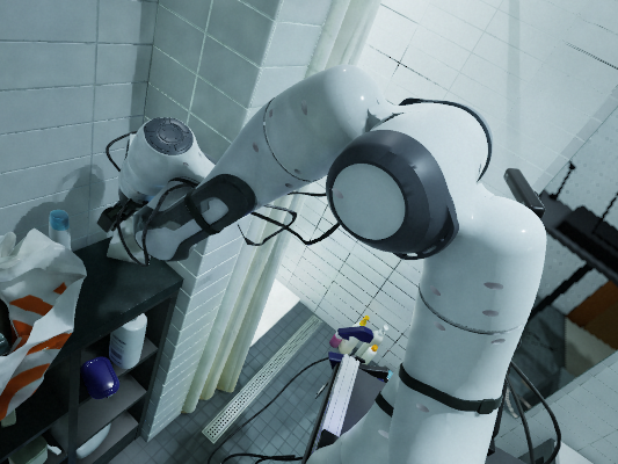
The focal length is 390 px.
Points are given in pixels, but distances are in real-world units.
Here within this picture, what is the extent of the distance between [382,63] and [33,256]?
1419mm

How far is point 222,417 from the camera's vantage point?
5.450 ft

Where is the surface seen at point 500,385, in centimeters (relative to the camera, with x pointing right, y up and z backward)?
(20.6, -16.5, -41.8)

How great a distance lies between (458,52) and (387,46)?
0.276 m

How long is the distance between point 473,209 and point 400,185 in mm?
94

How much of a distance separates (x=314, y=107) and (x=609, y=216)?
144.5cm

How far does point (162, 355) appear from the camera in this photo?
117.0 cm

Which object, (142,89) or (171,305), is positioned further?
(171,305)

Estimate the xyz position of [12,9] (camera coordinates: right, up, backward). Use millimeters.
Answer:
(-406, 304, -534)

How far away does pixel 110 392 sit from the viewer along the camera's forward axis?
969 mm

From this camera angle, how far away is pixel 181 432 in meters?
1.563

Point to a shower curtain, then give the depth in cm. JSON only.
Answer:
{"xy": [241, 312], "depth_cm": 130.9}

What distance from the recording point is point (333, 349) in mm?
2156

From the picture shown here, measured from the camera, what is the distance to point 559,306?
157.0cm

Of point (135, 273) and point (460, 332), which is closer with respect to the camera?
point (460, 332)

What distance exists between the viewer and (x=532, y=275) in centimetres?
34.4

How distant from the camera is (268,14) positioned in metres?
0.595
